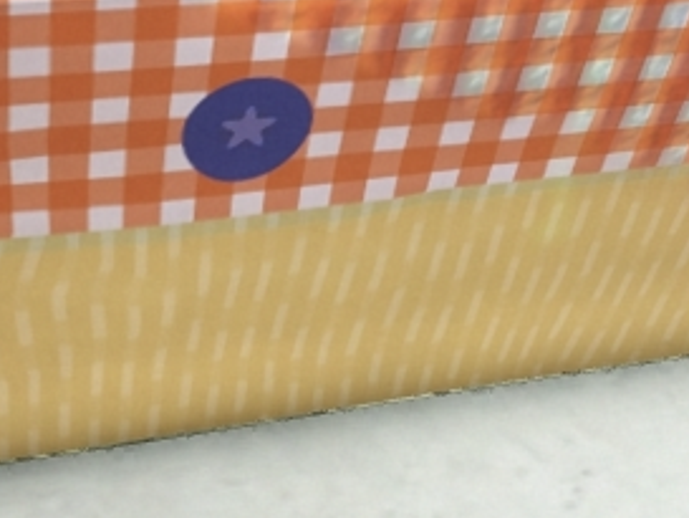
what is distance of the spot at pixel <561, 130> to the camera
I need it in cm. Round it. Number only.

23

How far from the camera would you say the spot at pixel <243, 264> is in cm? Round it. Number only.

23

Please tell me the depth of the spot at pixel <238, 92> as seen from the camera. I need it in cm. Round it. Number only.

21

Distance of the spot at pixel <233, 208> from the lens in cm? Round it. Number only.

22

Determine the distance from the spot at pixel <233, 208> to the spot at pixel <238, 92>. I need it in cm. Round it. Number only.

2

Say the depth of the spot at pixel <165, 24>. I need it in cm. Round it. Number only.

19

